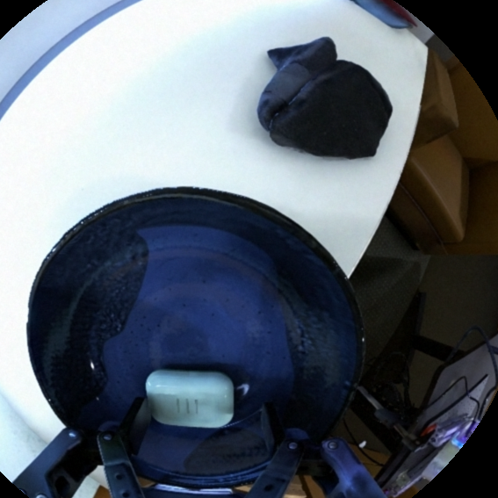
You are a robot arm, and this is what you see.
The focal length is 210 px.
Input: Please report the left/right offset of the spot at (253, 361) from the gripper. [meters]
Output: Right 0.033 m.
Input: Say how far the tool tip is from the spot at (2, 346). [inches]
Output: 10.1 in.
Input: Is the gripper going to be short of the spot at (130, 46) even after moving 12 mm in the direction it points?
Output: Yes.
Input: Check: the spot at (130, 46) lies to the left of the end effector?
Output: Yes.
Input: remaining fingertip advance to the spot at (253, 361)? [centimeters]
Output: 1.3 cm.
